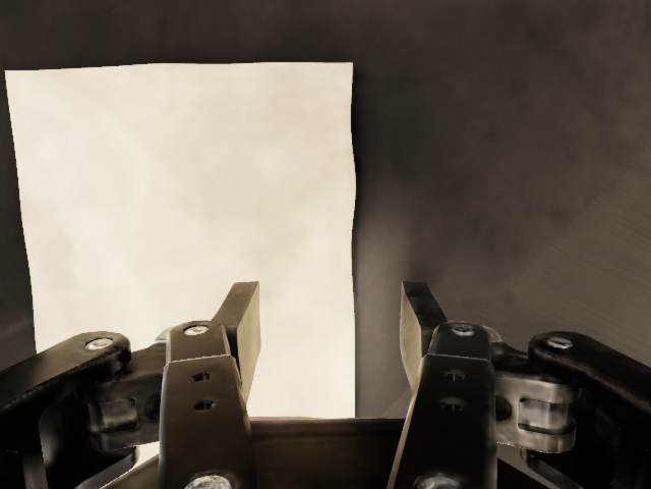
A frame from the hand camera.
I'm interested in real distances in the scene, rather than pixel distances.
**how far is it the spot at (97, 42) to the spot at (521, 317)
Roughly is fine. Reply in plain English.**
Taking depth into account, the spot at (97, 42) and the spot at (521, 317) are 16 cm apart.

**Can you measure the spot at (633, 123) to the spot at (515, 11)? Roughly is fine. Reply in plain English.**
The Euclidean distance from the spot at (633, 123) to the spot at (515, 11) measures 5 cm.

**What distance separates the spot at (97, 42) from the camera? Roughly is fine. Reply in plain English.**
From the viewpoint of this photo, the spot at (97, 42) is 16 cm away.

